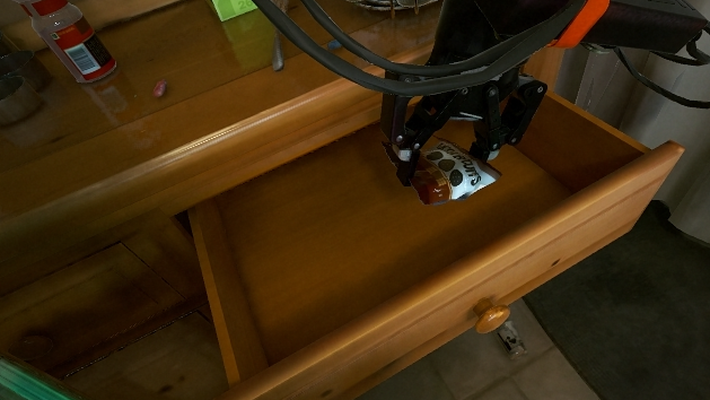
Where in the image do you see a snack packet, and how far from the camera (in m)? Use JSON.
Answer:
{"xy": [449, 162], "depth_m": 0.349}

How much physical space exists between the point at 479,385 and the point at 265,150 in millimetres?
878

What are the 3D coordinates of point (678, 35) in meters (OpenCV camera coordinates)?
(0.187, -0.095, 0.218)

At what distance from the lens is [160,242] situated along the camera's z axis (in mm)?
468

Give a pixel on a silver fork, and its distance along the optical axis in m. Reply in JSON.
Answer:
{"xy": [278, 46], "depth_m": 0.435}

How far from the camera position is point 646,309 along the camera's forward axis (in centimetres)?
102.4

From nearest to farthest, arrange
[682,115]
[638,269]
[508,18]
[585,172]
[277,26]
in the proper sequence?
[277,26] < [508,18] < [585,172] < [682,115] < [638,269]

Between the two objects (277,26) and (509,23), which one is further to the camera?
(509,23)

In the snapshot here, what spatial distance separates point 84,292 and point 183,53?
1.049 ft

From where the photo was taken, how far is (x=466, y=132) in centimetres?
66.7

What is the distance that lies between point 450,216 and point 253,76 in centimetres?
33.2

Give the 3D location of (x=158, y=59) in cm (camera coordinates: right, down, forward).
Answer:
(-25.4, -18.2, 48.7)

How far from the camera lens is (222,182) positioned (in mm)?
453

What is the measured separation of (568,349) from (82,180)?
43.98 inches

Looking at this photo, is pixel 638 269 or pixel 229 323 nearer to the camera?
pixel 229 323

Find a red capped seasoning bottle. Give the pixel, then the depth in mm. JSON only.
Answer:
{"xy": [96, 61], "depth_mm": 463}

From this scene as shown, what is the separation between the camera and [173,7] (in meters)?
0.602

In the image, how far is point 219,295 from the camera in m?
0.398

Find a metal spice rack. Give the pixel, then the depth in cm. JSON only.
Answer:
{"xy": [386, 7], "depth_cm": 43.5}

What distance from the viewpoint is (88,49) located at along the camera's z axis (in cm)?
45.2

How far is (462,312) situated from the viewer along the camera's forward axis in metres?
0.392
